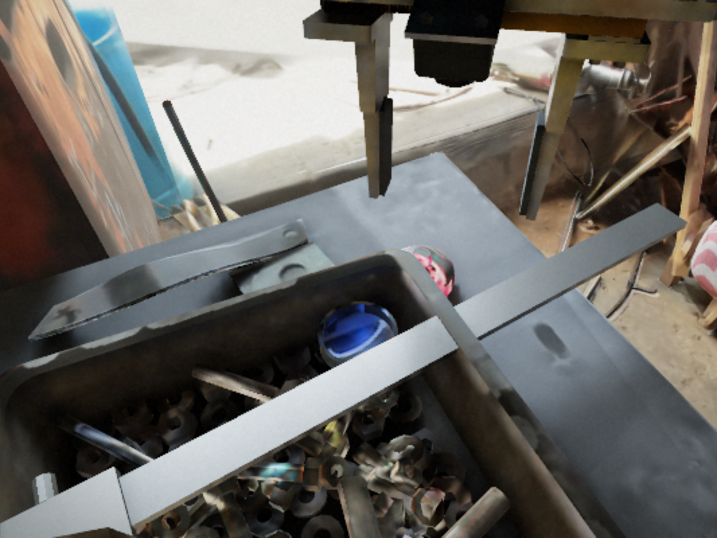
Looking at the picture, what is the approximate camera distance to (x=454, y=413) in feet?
0.82

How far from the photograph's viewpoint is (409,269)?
10.59 inches

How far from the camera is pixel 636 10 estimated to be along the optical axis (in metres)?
0.16

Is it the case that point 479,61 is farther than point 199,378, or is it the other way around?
point 199,378

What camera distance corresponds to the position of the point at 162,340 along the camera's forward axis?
0.25 meters

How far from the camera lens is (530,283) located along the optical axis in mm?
260

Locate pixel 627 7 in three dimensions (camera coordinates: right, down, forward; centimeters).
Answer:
(8.4, -8.1, 16.3)

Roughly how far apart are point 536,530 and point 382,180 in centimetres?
15.9

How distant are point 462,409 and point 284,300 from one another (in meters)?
0.10

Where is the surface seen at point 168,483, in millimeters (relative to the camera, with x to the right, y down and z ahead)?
(-71, 80, 200)

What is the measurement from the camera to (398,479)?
0.22 m

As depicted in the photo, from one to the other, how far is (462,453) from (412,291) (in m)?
0.08

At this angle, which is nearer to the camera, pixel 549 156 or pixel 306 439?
pixel 549 156

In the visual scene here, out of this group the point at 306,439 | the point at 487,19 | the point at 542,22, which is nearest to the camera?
the point at 487,19

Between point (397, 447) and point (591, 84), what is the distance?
157.1cm

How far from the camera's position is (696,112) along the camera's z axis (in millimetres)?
1285

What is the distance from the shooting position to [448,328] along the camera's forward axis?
24.2 cm

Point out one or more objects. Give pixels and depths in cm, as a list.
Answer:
- long metal bar (366, 521): 20.2 cm
